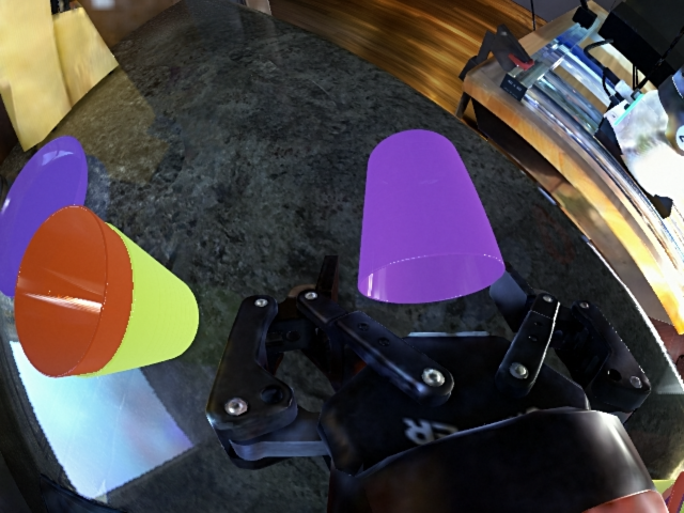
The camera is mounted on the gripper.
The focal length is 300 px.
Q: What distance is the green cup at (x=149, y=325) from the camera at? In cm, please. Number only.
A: 11.7
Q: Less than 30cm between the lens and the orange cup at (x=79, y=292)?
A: yes
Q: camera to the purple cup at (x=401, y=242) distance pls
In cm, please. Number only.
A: 12.6
